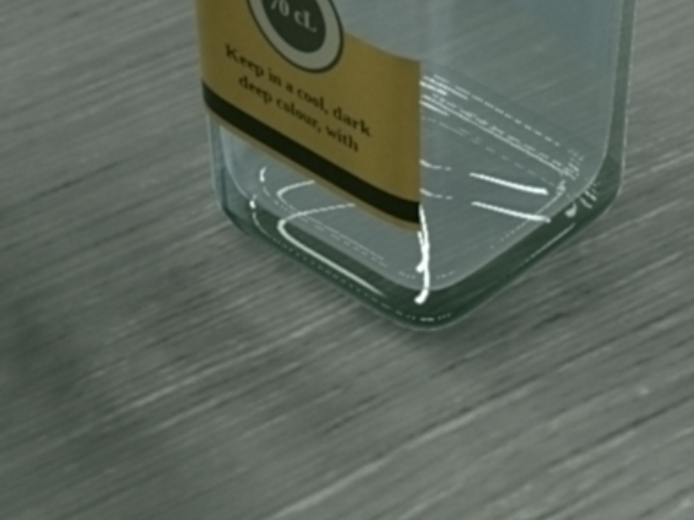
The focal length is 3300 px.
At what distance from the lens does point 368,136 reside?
56.9 cm

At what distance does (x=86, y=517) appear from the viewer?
22.22 inches

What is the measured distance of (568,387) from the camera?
58.7cm

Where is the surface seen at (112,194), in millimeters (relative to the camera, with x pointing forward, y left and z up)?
(631, 45, 12)

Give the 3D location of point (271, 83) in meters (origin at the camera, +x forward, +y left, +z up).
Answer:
(0.581, 0.013, 0.031)

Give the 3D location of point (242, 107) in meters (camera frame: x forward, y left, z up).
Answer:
(0.592, 0.019, 0.027)

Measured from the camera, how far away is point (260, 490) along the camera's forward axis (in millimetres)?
569

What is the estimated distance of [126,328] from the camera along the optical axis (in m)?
0.601

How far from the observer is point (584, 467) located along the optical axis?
0.571 m

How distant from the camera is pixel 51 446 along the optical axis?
0.578 m

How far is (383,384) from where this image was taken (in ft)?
1.931

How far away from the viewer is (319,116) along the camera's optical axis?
57.6 centimetres
